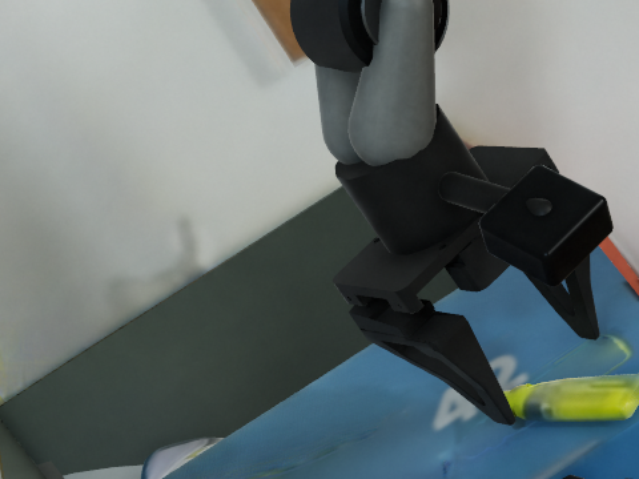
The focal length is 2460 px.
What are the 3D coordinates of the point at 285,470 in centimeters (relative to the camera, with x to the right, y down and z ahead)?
(-1.8, 12.0, 127.9)

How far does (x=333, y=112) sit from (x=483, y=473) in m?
0.192

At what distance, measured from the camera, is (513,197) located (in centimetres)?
106.2

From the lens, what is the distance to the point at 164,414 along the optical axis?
161.4 cm

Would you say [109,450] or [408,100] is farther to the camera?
[109,450]

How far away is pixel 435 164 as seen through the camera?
110.2 cm

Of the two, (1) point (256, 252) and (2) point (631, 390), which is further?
(1) point (256, 252)

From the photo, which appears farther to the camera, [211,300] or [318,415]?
[211,300]

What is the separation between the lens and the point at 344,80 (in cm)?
111.7

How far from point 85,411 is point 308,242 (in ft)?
0.599

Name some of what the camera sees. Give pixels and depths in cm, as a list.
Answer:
- yellow bottle (594, 406): 115.3 cm

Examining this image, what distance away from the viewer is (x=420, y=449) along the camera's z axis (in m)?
1.221

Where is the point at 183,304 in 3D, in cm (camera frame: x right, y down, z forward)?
(-8.8, 4.1, 158.2)

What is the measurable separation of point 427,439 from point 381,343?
0.303 feet

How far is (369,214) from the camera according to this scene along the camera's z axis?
3.671 feet

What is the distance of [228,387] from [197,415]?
28mm

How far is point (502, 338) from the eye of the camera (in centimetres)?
126.5

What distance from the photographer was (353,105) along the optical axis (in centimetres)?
110.2
